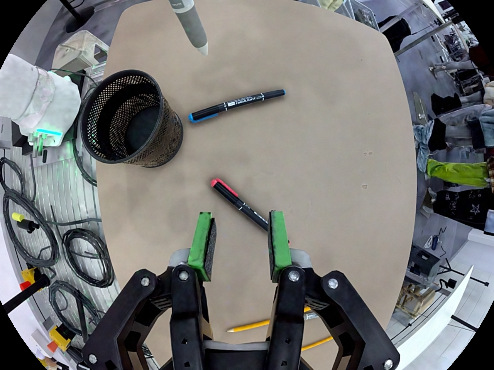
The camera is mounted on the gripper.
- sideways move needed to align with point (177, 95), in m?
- 0.089 m to the left
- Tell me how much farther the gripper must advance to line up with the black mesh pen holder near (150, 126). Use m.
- about 0.135 m
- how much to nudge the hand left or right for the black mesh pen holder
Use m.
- 0.120 m to the left
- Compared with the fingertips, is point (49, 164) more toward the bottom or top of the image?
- top
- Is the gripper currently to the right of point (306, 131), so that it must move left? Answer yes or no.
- no
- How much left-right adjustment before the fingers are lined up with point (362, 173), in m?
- 0.193 m to the right
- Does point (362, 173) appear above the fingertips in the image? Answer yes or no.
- yes
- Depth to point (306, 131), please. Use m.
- about 0.247 m
